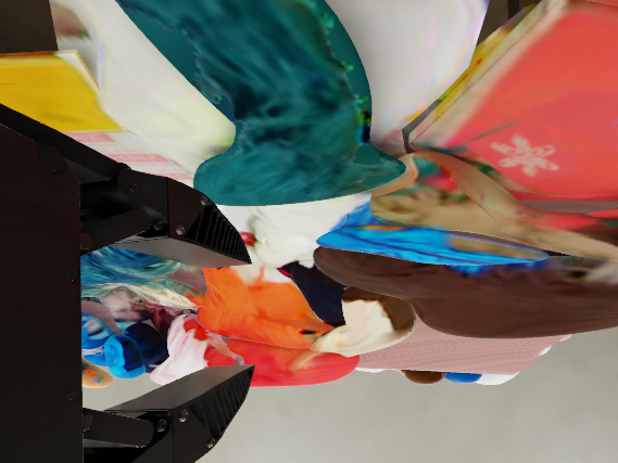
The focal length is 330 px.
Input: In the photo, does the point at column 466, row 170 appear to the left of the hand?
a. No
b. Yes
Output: a. No
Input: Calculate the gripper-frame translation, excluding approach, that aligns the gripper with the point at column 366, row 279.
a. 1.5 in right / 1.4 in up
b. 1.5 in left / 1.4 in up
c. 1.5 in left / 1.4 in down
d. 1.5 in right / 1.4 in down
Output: a. 1.5 in right / 1.4 in up
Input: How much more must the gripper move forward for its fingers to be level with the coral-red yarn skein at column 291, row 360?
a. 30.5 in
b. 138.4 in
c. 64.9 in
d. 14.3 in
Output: d. 14.3 in
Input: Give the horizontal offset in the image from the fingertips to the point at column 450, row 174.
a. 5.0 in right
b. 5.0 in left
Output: a. 5.0 in right
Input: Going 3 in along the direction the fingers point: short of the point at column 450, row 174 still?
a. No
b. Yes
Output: b. Yes
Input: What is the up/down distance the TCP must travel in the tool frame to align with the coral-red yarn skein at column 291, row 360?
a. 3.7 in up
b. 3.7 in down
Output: b. 3.7 in down
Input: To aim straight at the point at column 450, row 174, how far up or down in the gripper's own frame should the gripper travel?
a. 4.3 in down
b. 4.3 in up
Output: b. 4.3 in up
